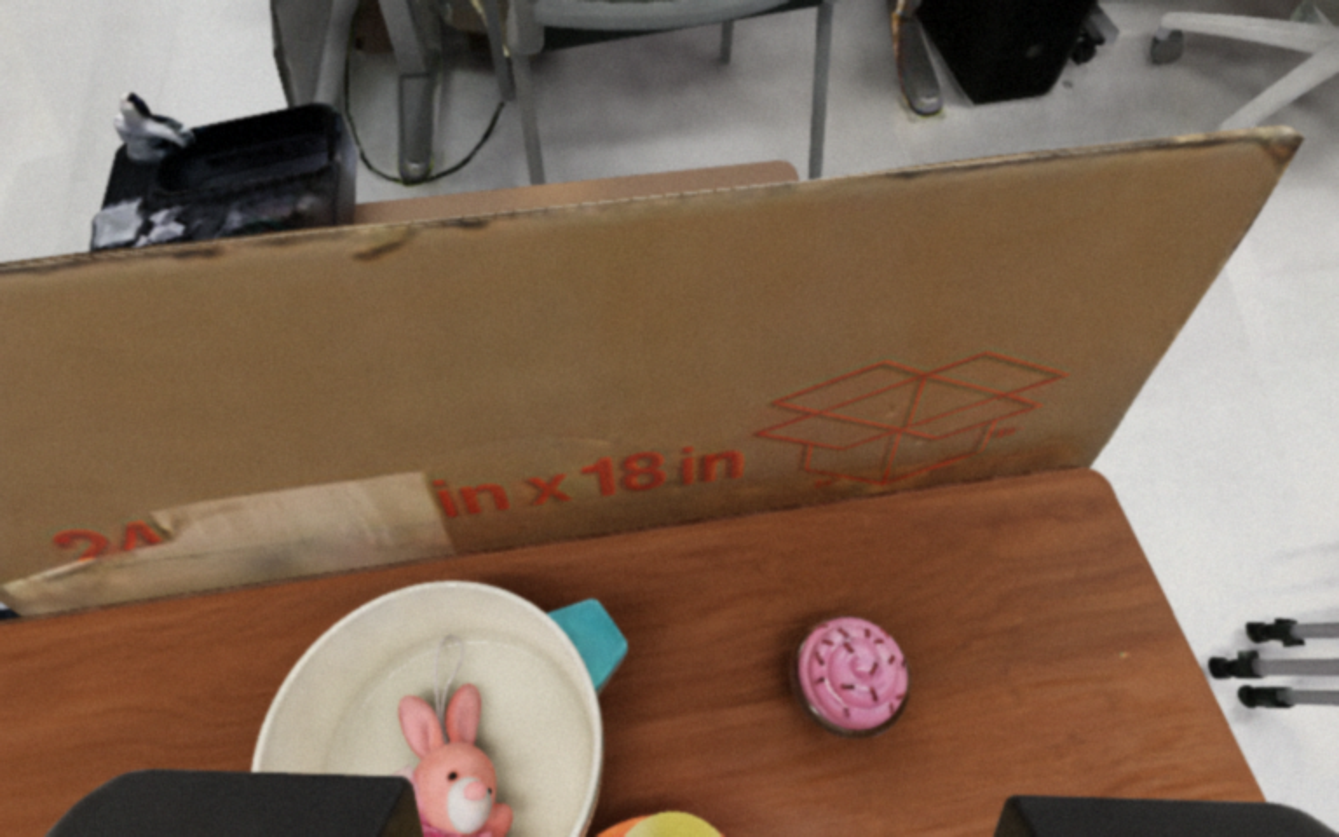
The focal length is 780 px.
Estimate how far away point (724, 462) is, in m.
0.408
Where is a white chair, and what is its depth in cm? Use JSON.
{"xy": [1308, 77], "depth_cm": 150.5}
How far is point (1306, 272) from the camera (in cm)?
147.1
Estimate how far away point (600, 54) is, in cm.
177.7
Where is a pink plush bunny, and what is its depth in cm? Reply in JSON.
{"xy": [440, 792], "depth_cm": 29.7}
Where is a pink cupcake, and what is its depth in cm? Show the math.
Pixel: (855, 693)
Opposite edges: (850, 615), (850, 738)
Size in the image = 738 - 615 = 123 px
Actual size ≈ 4.8 cm
Distance = focal length × actual size / size in the image = 780 × 4.8 / 123 = 30.4 cm
